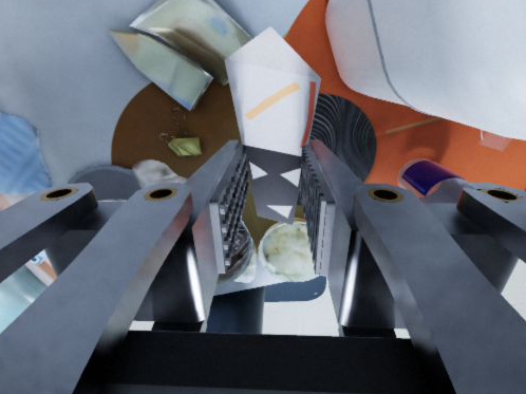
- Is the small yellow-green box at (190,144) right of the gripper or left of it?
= left
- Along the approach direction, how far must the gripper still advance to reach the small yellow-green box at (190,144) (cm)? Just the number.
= 23.3
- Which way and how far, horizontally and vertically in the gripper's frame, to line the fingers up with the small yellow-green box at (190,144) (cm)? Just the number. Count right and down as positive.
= [-11.6, 5.1]
